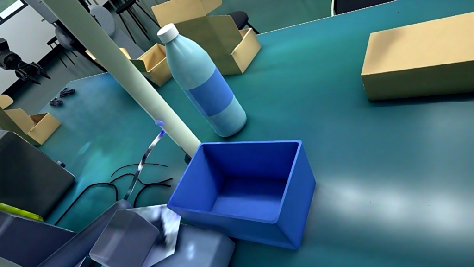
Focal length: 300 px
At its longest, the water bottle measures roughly 0.22 m.
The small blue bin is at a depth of 0.48 m.
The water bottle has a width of 0.07 m.
